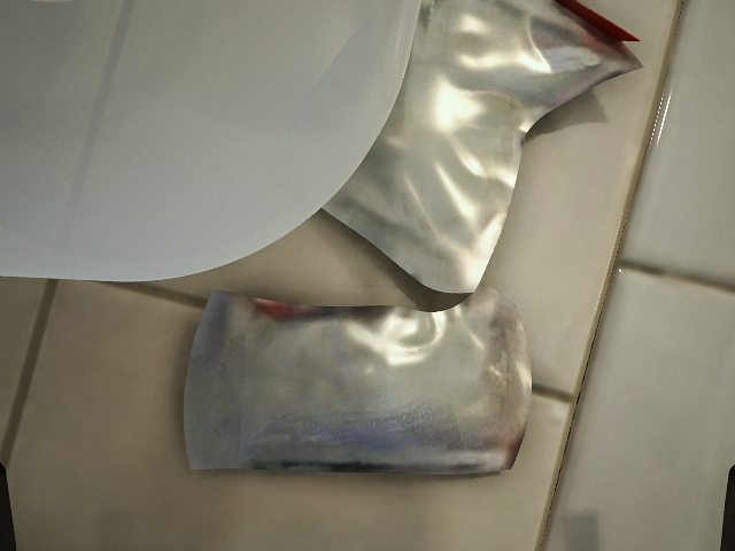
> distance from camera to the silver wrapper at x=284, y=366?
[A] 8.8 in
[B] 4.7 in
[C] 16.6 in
[B]
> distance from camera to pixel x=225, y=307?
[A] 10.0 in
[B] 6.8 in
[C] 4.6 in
[C]
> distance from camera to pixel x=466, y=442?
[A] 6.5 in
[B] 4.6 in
[B]
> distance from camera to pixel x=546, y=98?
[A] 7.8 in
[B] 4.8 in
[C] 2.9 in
[B]
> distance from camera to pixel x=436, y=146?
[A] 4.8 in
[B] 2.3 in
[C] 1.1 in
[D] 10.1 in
[A]
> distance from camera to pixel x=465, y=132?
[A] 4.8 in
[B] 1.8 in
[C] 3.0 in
[A]
